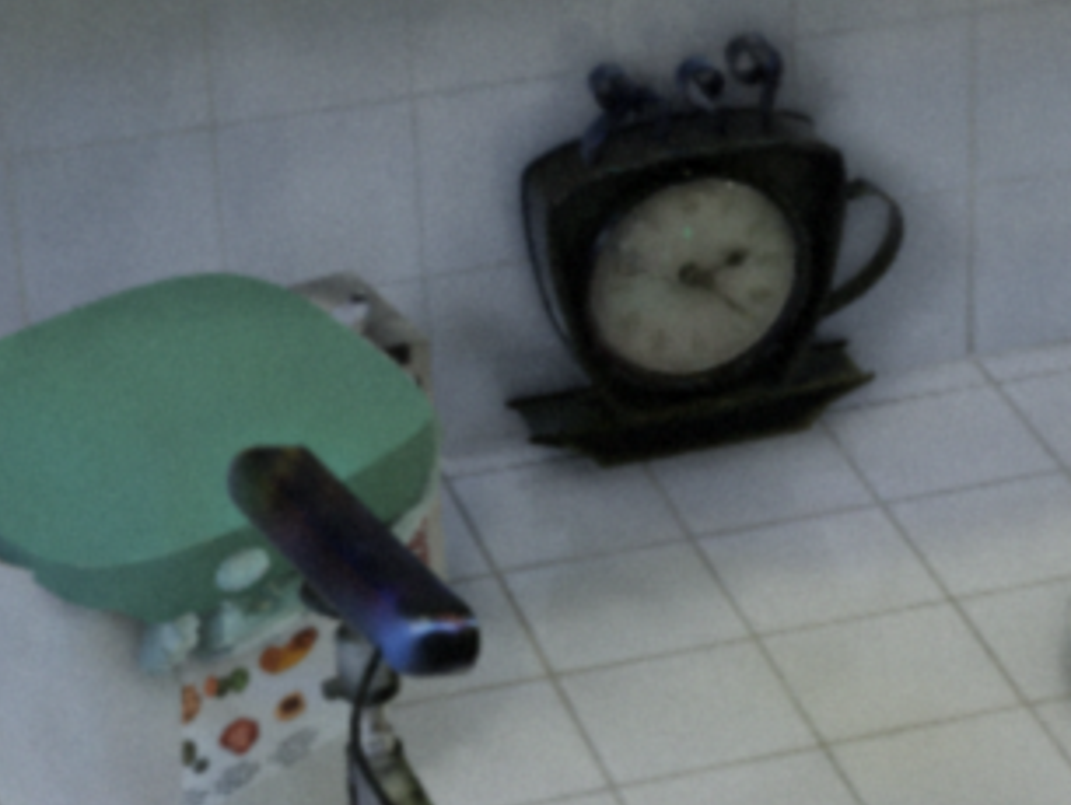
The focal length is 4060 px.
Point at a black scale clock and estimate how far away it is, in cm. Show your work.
Location: (701, 288)
Edges: (693, 451), (721, 77)
Span in pixels = √((721 - 693)² + (451 - 77)²) = 375 px
Real span ≈ 22.3 cm
Depth = focal length · real span / span in pixels = 4060 · 22.3 / 375 = 241.4 cm
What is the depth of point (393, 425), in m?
1.923
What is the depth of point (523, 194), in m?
2.274
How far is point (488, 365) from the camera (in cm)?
232.4
